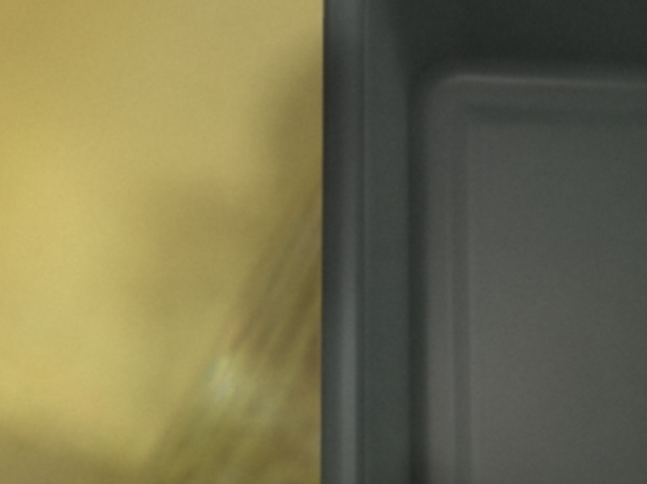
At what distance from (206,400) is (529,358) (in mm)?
117

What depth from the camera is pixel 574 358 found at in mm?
160

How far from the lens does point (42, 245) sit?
0.782ft

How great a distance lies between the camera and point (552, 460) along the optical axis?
0.507 feet

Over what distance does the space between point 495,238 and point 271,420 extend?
10.7cm

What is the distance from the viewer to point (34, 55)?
250mm

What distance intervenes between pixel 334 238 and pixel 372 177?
16mm

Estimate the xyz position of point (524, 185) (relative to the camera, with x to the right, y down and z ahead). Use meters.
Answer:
(0.051, -0.014, 0.168)

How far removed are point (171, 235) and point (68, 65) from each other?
7.1 cm

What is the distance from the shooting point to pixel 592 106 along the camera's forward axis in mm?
174

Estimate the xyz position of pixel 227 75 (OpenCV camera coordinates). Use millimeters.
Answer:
(-34, -59, 249)

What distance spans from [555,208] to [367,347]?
84 millimetres

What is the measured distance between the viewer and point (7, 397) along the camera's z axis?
0.23 m

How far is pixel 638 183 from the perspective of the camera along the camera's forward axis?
0.554 feet

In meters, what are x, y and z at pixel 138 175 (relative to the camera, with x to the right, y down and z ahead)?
(-0.065, -0.022, 0.242)

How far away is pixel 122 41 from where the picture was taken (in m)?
0.25

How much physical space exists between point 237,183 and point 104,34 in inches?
2.81

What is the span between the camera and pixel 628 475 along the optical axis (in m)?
0.15
